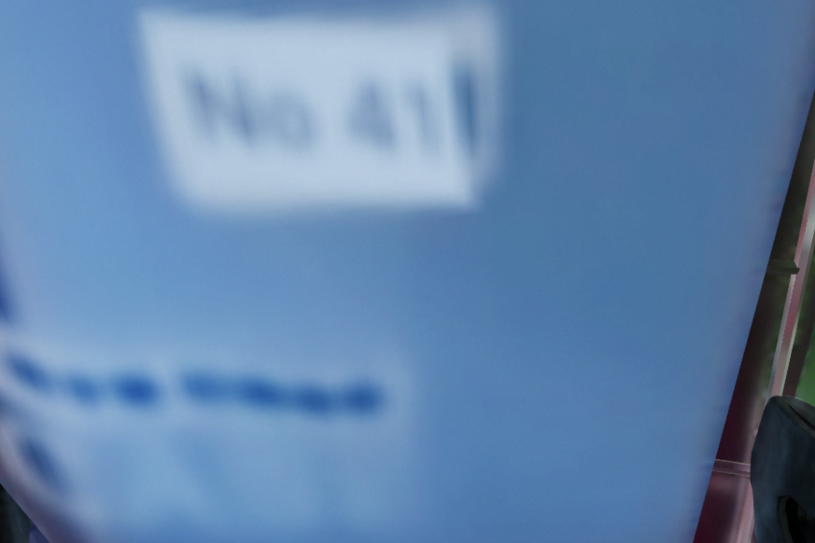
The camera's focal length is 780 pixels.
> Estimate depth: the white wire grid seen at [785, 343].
The white wire grid seen at [785, 343] sits about 16.2 centimeters away.
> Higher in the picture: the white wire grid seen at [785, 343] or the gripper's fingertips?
The white wire grid seen at [785, 343] is higher in the picture.
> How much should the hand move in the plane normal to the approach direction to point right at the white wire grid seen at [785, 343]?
The in-plane displacement from the gripper axis to the white wire grid seen at [785, 343] amounts to 8.4 centimeters to the right and 2.6 centimeters down.
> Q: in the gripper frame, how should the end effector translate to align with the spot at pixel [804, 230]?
8.1 centimeters to the right and 0.1 centimeters up.
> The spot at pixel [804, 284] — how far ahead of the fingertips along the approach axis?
5.3 centimeters along the approach axis.
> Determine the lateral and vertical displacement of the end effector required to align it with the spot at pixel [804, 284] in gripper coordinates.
To line the gripper up with the spot at pixel [804, 284] in its own frame, it should move 8.4 centimeters to the right and 1.1 centimeters down.
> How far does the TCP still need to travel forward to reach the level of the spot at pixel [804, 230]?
Something like 5.4 centimeters.
